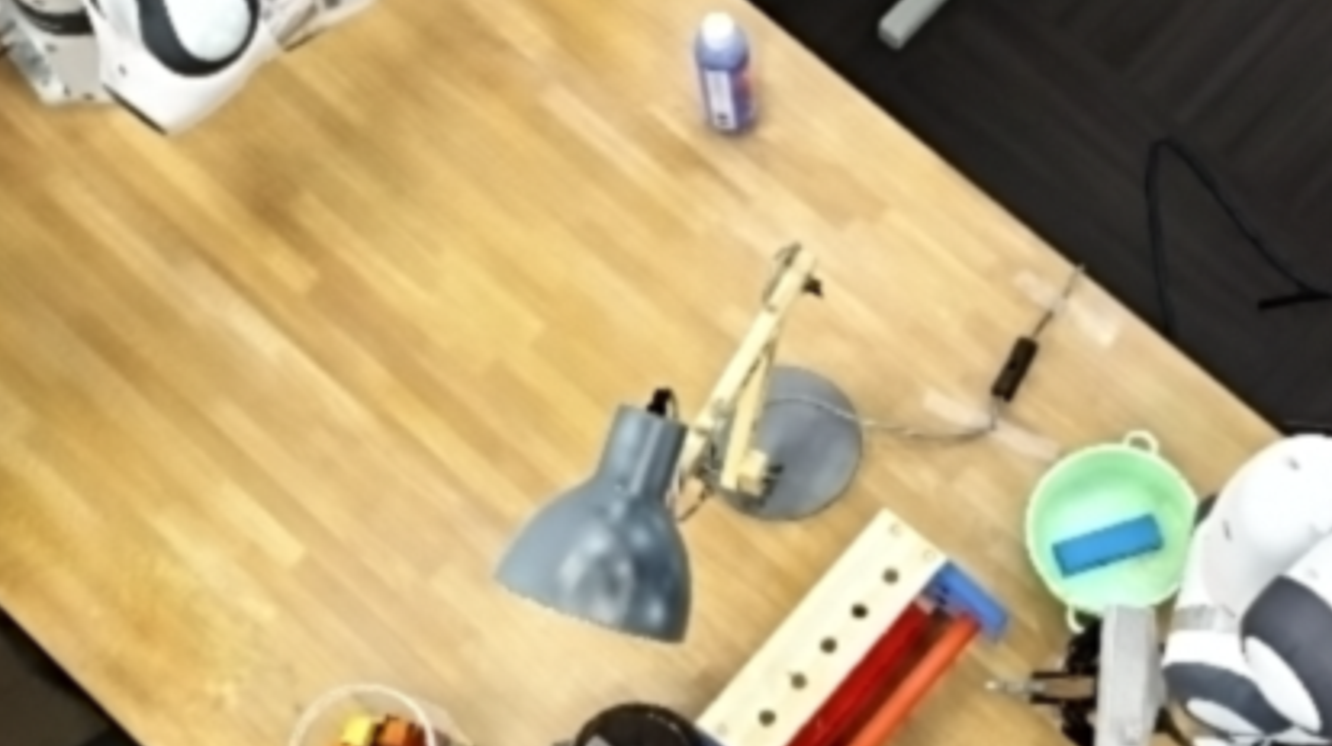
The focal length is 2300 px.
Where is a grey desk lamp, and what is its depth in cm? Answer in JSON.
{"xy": [773, 471], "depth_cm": 203.5}
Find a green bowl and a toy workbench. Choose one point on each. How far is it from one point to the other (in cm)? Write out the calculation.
Green bowl: at (1114, 471), depth ≈ 208.0 cm
Toy workbench: at (863, 641), depth ≈ 193.9 cm
Gap across the image ≈ 27.7 cm
Depth gap = 208.0 - 193.9 = 14.1 cm
Straight-line distance = √(gap across the image² + depth gap²) = √(27.7² + 14.1²) = 31.1 cm
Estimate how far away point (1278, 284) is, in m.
2.952
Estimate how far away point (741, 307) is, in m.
2.155
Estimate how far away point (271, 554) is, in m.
2.110
